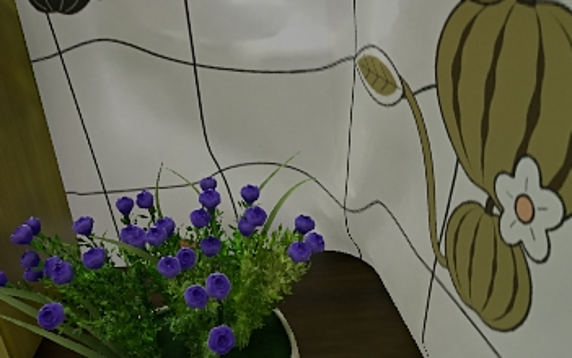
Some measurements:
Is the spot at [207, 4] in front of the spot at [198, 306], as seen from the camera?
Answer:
no
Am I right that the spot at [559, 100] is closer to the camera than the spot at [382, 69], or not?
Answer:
yes
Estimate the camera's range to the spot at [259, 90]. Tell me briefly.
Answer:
Roughly 12.7 inches from the viewpoint.
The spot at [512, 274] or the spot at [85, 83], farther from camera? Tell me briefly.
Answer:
Farther: the spot at [85, 83]
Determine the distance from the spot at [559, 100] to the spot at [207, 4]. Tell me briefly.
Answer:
8.3 inches or so.
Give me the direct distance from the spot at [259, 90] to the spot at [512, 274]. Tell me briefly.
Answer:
Around 7.9 inches.
